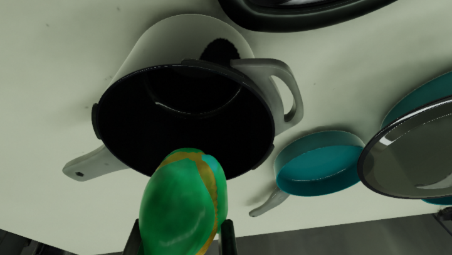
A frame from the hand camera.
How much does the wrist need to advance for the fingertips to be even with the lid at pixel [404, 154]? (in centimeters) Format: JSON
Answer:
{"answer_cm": 5}
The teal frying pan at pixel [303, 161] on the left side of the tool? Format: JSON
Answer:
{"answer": false}
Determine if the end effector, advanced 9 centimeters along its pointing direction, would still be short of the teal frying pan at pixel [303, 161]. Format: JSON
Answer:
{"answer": true}
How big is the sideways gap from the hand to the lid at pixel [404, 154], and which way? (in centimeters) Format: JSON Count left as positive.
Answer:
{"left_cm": -16}
